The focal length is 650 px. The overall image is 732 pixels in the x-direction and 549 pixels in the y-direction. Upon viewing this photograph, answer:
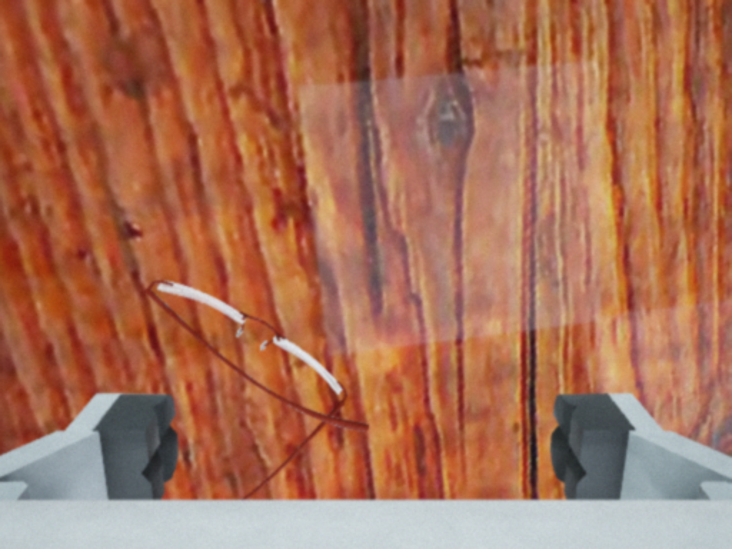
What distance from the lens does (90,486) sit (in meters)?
0.12

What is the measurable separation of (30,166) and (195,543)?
32.2 cm

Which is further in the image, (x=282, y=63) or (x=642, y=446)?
(x=282, y=63)

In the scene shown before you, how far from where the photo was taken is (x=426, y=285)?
382 mm

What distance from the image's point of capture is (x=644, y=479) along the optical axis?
4.52 inches

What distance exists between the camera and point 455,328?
0.39m

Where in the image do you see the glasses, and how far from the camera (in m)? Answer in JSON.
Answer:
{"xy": [218, 303], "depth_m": 0.349}

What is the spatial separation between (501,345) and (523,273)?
0.05 metres

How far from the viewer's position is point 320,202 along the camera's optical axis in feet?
1.20

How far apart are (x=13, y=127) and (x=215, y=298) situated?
13.5cm

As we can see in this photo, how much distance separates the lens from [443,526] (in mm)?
78

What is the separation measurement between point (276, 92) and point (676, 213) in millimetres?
246

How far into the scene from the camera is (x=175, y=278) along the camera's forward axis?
0.36 meters

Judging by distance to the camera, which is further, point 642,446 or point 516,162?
point 516,162

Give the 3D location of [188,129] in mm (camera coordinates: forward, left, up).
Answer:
(348, 95, 77)

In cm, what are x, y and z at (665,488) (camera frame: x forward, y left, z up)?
(11.1, -5.1, -3.6)

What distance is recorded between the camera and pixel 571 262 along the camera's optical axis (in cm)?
39.0

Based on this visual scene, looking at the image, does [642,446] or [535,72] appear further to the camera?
[535,72]
